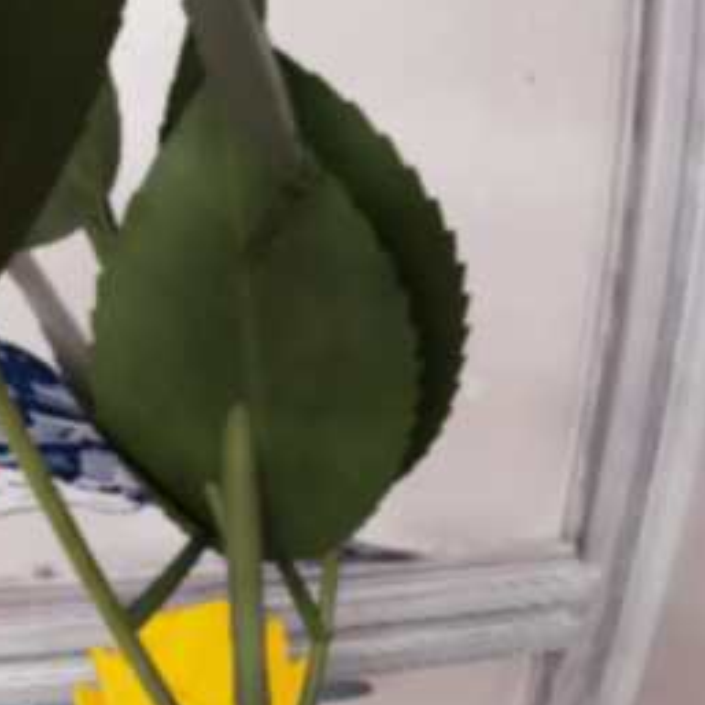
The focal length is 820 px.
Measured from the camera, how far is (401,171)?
72mm

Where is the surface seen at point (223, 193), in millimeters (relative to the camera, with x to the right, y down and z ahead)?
(-11, -13, 67)

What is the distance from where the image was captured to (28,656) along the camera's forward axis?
0.256 m

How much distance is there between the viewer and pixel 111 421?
7.3 cm

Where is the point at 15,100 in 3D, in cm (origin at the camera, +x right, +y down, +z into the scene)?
(-1.8, -1.4, 4.1)

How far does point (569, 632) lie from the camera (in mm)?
310

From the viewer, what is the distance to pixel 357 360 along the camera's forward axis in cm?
7.1

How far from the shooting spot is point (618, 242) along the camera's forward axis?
11.64 inches

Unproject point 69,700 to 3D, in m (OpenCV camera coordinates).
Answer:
(-0.098, 0.118, 0.254)

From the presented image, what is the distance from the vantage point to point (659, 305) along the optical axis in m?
0.282

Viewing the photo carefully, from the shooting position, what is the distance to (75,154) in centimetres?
7.8

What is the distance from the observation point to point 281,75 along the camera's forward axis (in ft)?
0.236
